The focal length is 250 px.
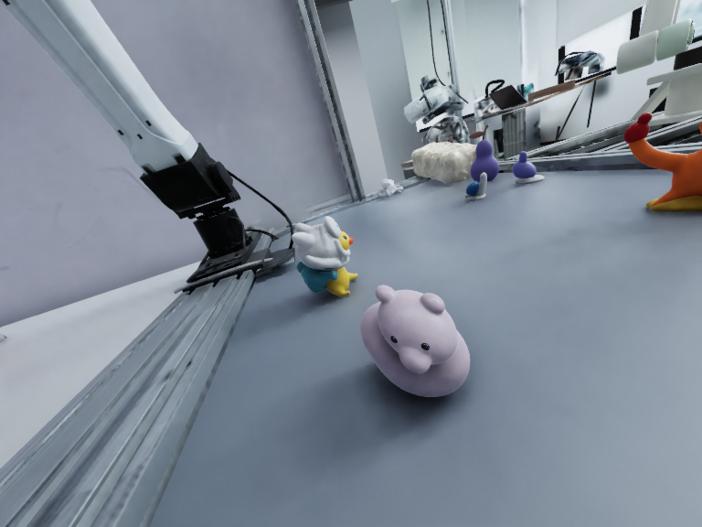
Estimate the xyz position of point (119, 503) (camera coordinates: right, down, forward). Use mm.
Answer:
(-83, 86, 88)

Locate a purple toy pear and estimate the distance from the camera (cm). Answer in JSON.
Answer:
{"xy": [481, 164], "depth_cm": 42.1}

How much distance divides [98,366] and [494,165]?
1.863 feet

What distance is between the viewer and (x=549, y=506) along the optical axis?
2.68 inches

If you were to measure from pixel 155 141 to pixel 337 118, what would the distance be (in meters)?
0.361

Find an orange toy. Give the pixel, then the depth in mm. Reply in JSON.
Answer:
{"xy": [683, 170], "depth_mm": 172}

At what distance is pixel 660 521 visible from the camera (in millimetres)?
61

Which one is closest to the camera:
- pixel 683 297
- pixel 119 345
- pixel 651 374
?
pixel 651 374

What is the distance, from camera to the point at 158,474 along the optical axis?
4.04 inches

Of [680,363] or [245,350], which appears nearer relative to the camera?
[680,363]

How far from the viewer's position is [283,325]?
194mm

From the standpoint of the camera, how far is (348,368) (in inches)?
5.29

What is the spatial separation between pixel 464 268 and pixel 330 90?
0.500 metres

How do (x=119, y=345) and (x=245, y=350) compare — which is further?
(x=119, y=345)

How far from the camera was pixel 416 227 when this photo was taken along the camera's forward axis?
0.320 metres

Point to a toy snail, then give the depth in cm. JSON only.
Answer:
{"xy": [474, 194], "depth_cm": 35.1}

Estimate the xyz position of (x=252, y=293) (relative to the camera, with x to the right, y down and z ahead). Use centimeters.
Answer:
(-10.9, 3.3, 27.5)

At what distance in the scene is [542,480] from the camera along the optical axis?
73 millimetres

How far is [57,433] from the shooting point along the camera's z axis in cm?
14.1

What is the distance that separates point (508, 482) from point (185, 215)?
0.429 m
